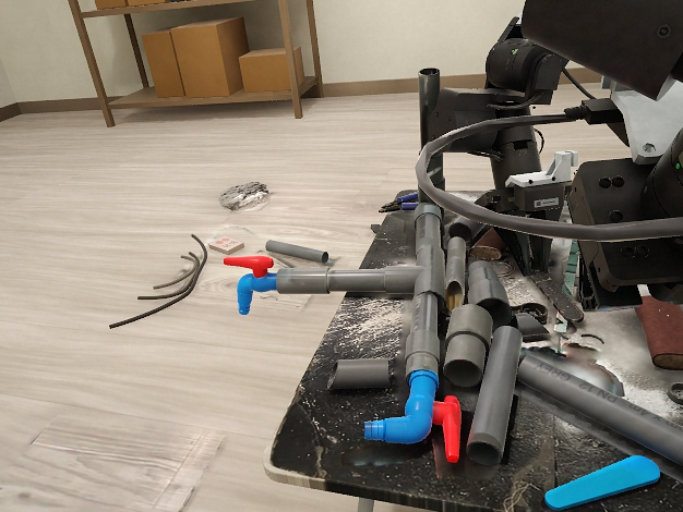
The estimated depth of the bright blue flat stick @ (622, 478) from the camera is 15.7in.
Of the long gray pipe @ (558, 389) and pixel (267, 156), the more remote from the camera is pixel (267, 156).
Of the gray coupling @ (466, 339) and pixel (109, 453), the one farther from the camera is pixel (109, 453).
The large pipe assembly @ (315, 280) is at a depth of 25.8in.
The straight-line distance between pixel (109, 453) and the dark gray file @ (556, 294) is 26.8in.
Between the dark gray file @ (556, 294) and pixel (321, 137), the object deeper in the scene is pixel (321, 137).
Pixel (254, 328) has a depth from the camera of 42.6in.
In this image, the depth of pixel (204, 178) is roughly 75.5in.
